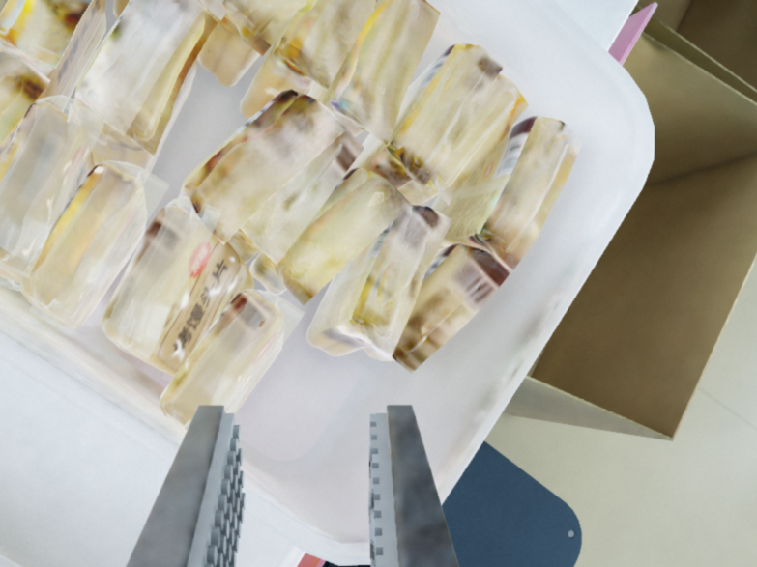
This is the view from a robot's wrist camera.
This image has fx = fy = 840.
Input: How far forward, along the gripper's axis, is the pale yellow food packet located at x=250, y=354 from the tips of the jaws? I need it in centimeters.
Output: 12.2 cm
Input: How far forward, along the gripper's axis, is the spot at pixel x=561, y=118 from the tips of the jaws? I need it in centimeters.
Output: 22.3 cm
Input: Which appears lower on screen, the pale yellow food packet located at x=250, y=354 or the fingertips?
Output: the fingertips
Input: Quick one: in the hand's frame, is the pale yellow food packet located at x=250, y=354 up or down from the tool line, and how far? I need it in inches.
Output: 1.7 in down
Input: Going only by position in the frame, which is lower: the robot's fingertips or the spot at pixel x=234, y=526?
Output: the spot at pixel x=234, y=526
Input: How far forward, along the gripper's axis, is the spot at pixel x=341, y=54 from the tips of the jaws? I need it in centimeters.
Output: 18.0 cm
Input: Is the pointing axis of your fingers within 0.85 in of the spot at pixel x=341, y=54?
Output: no
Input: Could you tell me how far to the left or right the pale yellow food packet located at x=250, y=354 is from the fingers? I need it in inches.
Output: 1.0 in left
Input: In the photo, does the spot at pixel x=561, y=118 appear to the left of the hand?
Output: no
